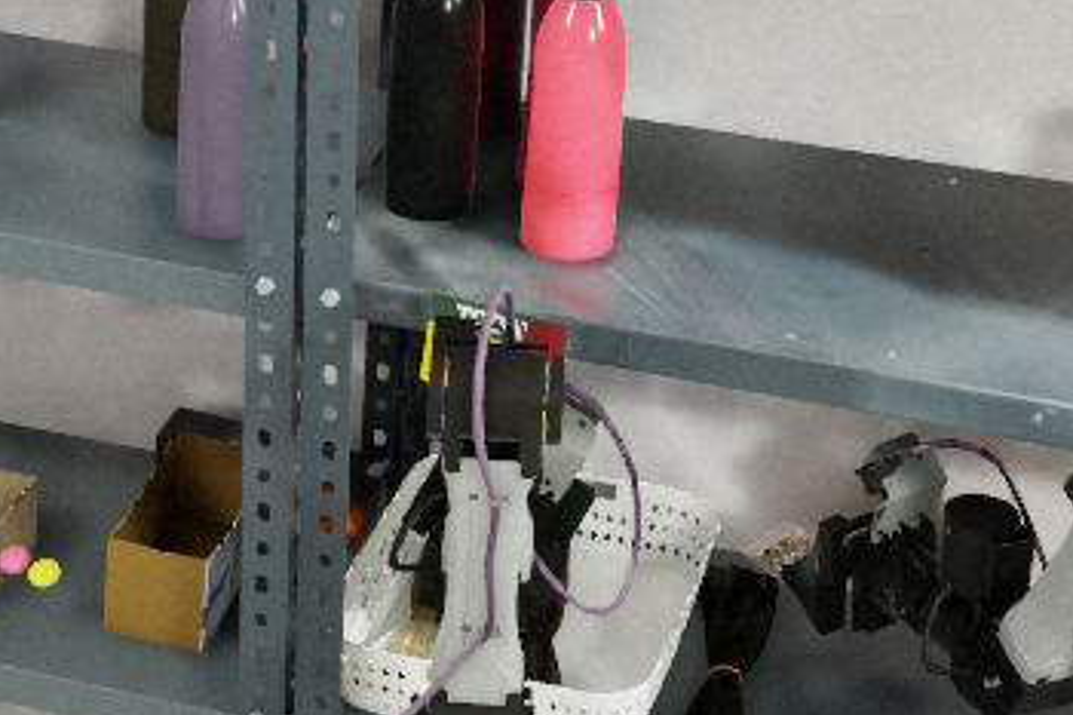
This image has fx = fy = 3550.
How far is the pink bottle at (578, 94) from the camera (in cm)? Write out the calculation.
Real size: about 20.1 cm
Edges: (564, 260), (586, 0)
Size in the image = sqrt((586 - 564)^2 + (260 - 0)^2) = 261 px
Distance from the camera = focal length * real size / size in the image = 3550 * 20.1 / 261 = 273.4 cm
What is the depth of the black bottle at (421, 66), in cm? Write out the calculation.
Real size: about 6.8 cm
Edges: (389, 65), (480, 69)
Size in the image = sqrt((480 - 389)^2 + (69 - 65)^2) = 91 px
Distance from the camera = focal length * real size / size in the image = 3550 * 6.8 / 91 = 265.3 cm
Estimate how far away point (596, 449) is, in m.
3.014
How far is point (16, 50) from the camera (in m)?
3.020
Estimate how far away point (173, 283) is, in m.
2.649
